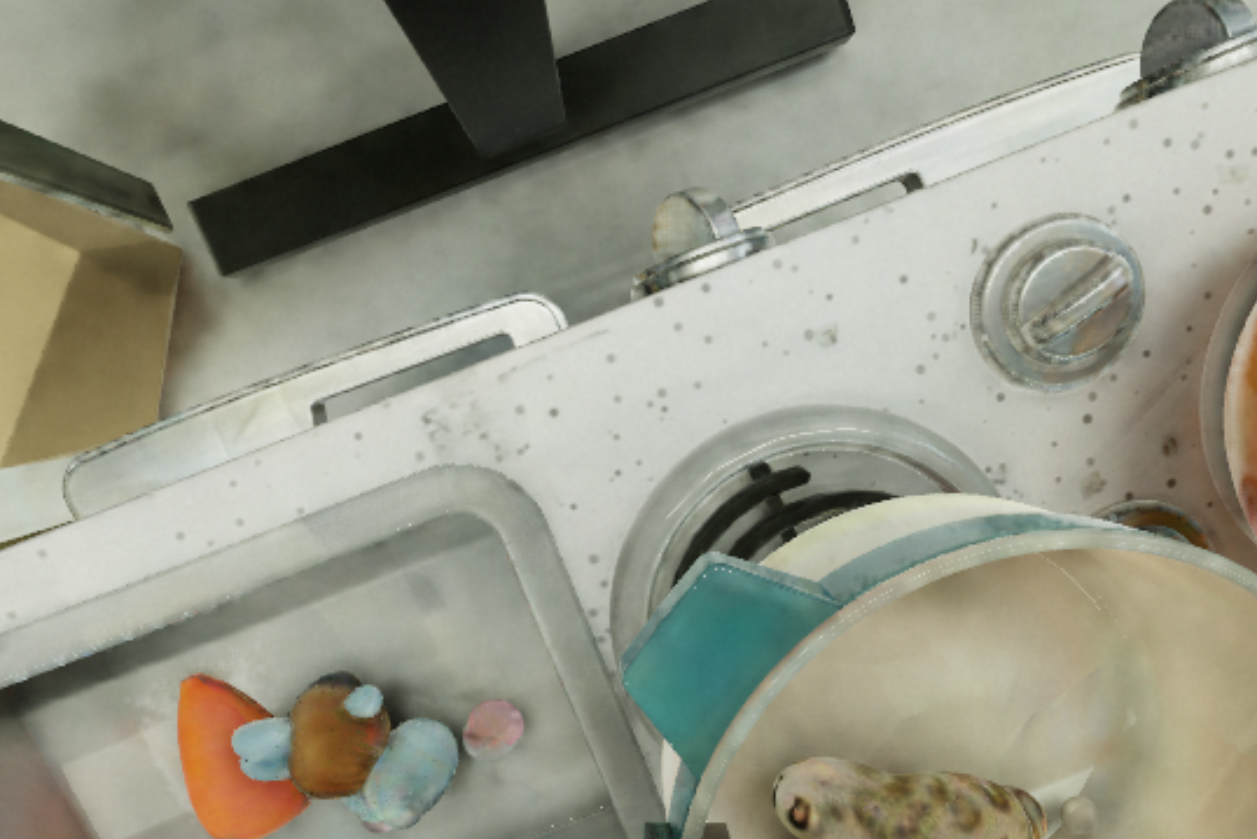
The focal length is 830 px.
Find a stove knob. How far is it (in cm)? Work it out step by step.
Position in the image: (1068, 293)
Endpoints: (1002, 302), (1132, 302)
Apparent size = 1132 − 1002 = 130 px
Real size ≈ 3.7 cm
Distance from the camera = focal length × real size / apparent size = 830 × 3.7 / 130 = 23.6 cm
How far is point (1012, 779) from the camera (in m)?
0.201
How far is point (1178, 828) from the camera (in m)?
0.184
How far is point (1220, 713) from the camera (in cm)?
17.3
